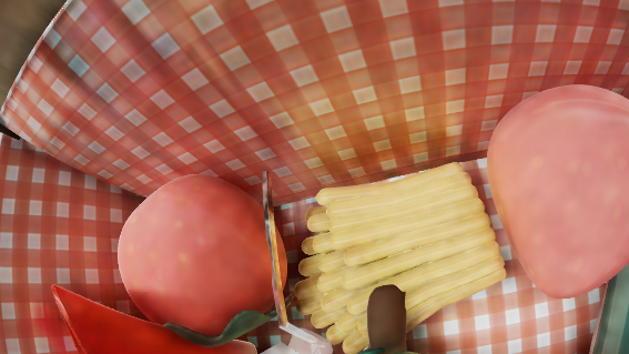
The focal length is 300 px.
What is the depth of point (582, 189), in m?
0.044
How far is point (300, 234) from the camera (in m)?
0.109
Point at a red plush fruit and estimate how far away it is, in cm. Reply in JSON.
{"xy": [199, 240], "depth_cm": 6.8}
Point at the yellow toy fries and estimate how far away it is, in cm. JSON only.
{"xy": [422, 253], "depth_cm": 7.9}
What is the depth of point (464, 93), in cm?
6.5
